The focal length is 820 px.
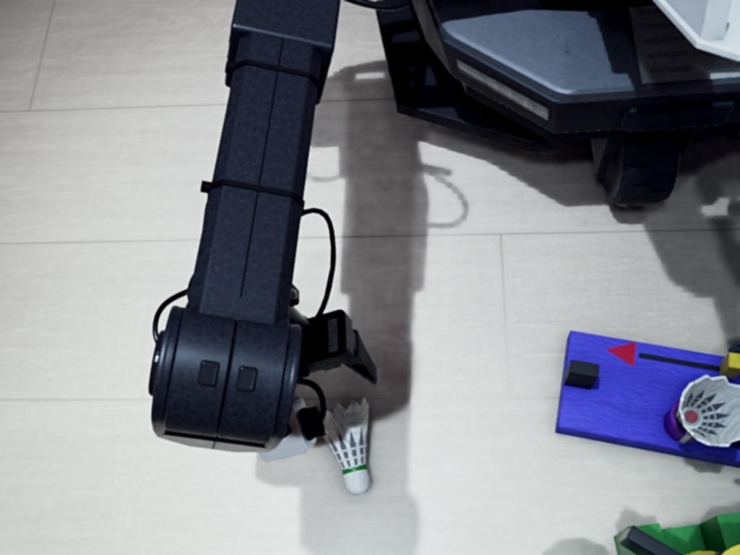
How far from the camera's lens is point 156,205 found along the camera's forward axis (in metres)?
1.009

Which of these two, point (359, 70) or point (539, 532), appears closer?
point (539, 532)

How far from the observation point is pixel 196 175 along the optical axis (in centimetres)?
102.2

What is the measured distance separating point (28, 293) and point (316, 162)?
14.84 inches

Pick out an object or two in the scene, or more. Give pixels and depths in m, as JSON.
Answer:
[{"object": "shuttlecock", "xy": [341, 433], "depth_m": 0.825}]

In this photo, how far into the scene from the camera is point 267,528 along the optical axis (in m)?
0.838

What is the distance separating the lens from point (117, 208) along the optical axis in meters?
1.011

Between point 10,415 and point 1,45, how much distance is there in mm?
536

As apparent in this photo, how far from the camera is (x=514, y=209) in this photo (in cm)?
96.6

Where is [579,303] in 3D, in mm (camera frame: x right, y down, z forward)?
(232, 29, 911)

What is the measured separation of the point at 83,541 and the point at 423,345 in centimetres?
41.1

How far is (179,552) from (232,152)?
0.532 meters

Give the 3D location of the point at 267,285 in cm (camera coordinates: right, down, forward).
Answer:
(-5.2, 0.4, 41.7)

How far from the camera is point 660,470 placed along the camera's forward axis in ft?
2.723

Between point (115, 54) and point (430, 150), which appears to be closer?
point (430, 150)

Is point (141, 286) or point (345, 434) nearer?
point (345, 434)

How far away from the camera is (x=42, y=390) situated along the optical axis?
0.920 meters

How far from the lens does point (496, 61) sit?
747 mm
